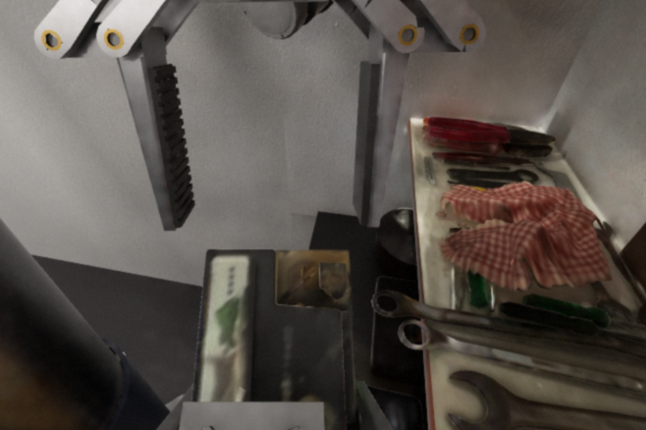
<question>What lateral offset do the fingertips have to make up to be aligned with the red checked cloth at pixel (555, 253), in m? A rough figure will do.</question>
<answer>Right 0.32 metres</answer>
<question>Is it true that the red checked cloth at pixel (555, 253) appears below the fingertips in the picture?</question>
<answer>Nope</answer>
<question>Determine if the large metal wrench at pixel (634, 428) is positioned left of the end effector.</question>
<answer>Nope</answer>
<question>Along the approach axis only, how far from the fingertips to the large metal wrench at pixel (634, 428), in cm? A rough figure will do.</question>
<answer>13 centimetres</answer>
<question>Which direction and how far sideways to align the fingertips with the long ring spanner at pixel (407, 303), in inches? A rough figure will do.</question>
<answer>Right 6 inches</answer>
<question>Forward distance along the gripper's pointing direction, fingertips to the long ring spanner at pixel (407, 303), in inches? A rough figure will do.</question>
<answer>9 inches</answer>
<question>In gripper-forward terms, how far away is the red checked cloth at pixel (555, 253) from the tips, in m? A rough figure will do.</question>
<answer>0.22 metres</answer>
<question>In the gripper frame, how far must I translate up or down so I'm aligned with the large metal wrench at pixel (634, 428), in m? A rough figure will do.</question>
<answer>Down 0.09 metres</answer>
